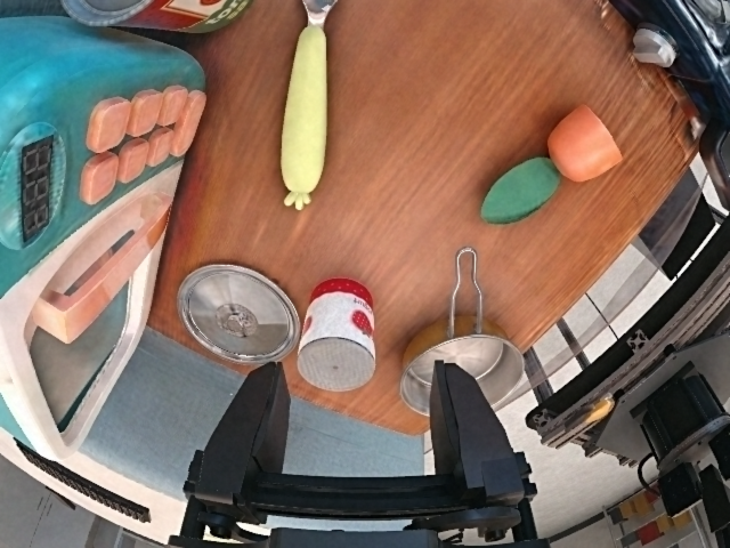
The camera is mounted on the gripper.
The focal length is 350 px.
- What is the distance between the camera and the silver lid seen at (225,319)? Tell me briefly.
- Looks like 0.245 m.
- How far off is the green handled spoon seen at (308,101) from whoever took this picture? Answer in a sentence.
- The green handled spoon seen at (308,101) sits about 0.154 m away.
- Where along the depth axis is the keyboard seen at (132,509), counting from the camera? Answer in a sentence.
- It's 0.495 m away.
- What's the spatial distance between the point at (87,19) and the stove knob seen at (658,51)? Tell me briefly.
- Around 0.266 m, point to point.
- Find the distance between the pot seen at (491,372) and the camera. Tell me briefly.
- Maybe 0.280 m.
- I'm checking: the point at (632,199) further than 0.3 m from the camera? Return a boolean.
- false
